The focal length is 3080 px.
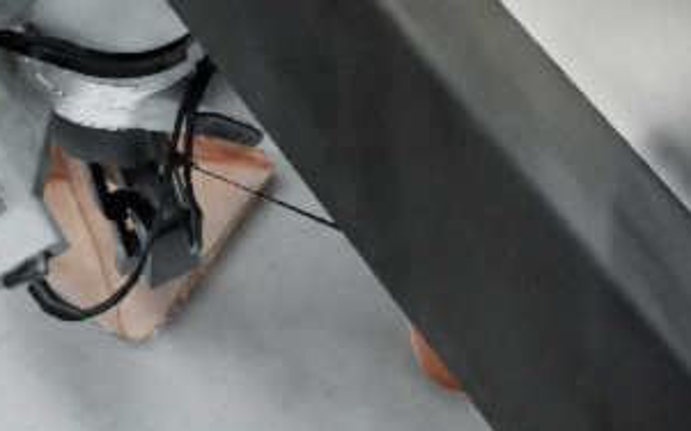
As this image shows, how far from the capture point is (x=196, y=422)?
1472 millimetres

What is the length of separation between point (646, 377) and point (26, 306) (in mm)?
964

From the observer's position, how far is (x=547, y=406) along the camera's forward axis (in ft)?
2.100

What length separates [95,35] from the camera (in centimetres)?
122.3

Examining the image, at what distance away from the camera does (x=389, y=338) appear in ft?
4.990

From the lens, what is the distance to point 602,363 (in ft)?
2.001

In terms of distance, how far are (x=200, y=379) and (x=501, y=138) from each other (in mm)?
883

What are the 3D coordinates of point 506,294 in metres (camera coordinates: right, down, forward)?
(0.033, 0.017, 0.643)

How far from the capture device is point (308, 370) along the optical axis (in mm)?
1502

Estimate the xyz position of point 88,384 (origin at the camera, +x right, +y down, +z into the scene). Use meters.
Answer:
(-0.125, 0.082, 1.491)

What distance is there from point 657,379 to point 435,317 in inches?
3.99

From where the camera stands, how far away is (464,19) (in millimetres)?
623

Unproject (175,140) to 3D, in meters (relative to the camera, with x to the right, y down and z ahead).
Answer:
(-0.070, -0.031, 1.274)

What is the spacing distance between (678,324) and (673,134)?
36mm

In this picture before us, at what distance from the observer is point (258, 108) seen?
29.42 inches

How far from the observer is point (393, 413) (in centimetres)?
148.0
